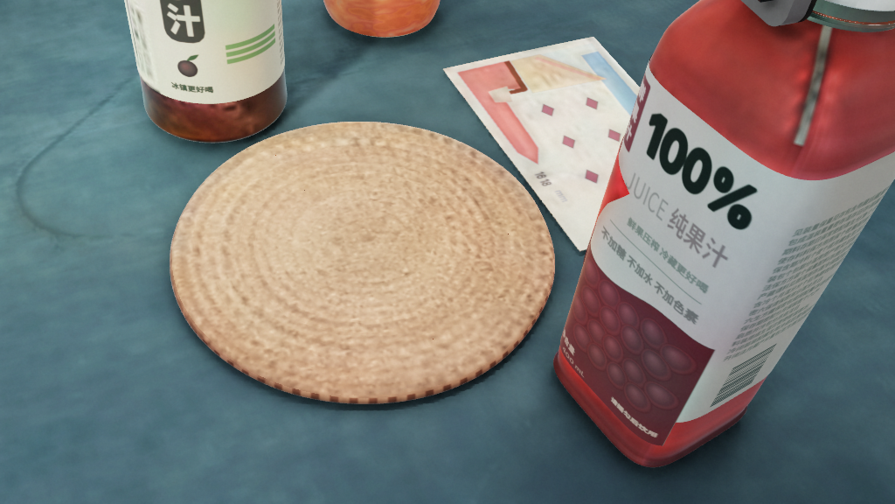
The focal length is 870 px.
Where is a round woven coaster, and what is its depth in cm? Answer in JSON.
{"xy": [443, 269], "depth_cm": 34.9}
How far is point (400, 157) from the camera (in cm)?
39.4
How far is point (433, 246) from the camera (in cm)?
35.7
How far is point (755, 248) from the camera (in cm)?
21.9
